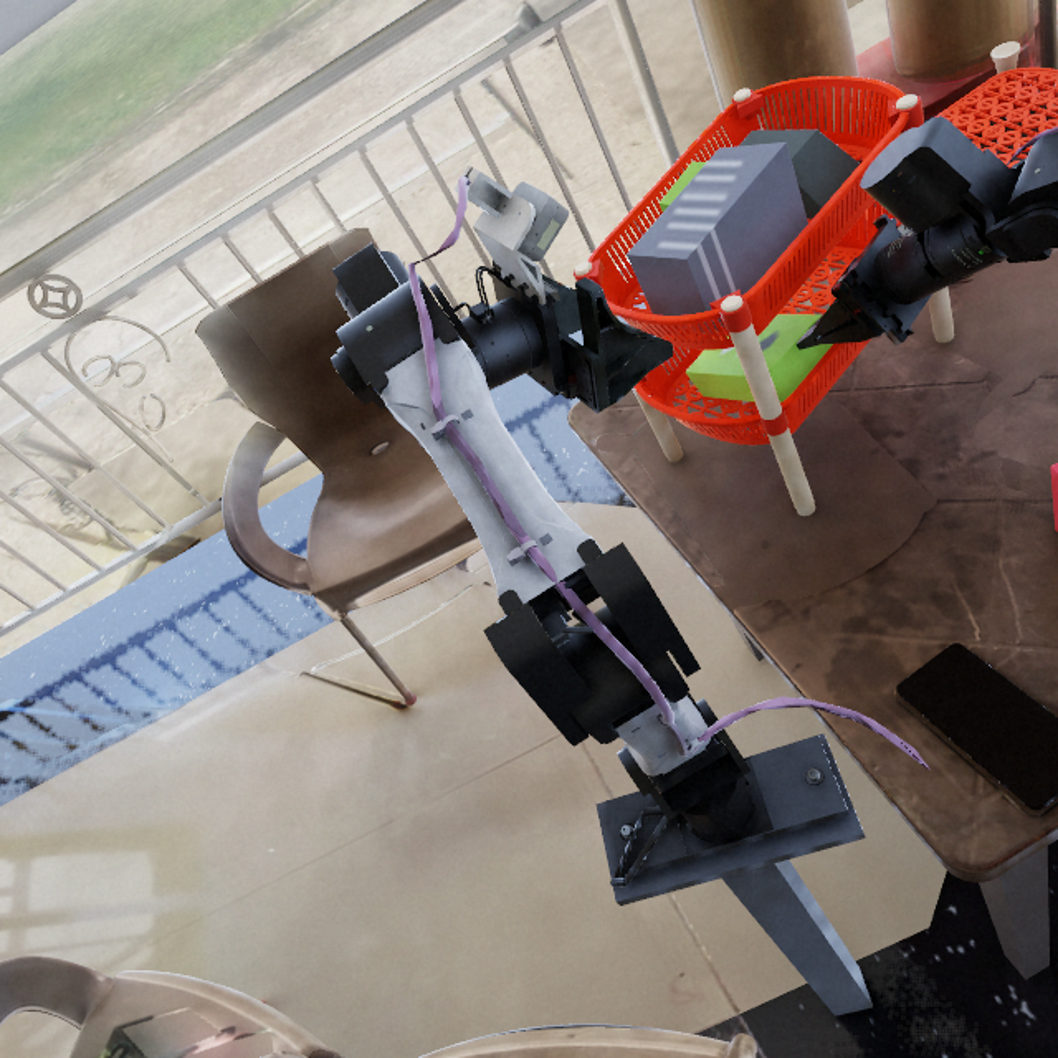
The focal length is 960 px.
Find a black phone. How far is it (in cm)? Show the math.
Pixel: (948, 693)
Edges: (970, 756), (1026, 693)
Span in the image = √((1026 - 970)² + (756 - 693)²) = 84 px
Actual span ≈ 7.4 cm
Depth = focal length × actual span / span in the image = 960 × 7.4 / 84 = 84.6 cm
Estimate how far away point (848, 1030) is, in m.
1.295
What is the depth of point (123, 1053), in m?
1.356
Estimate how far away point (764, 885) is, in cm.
93.6
